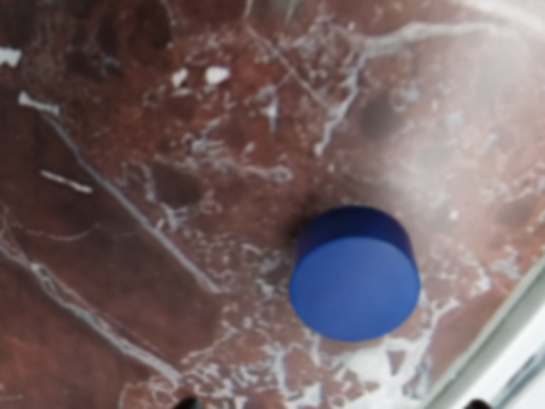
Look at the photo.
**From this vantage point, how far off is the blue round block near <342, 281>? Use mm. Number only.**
116

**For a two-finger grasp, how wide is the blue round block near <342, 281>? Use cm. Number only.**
2.8

